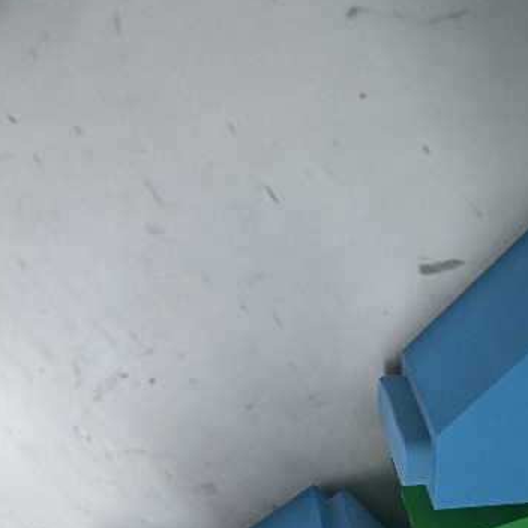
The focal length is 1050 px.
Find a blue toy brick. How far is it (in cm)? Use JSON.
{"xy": [476, 434], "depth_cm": 18.3}
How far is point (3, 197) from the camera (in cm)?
19.6
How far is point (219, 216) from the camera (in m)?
0.198
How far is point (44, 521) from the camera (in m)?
0.232
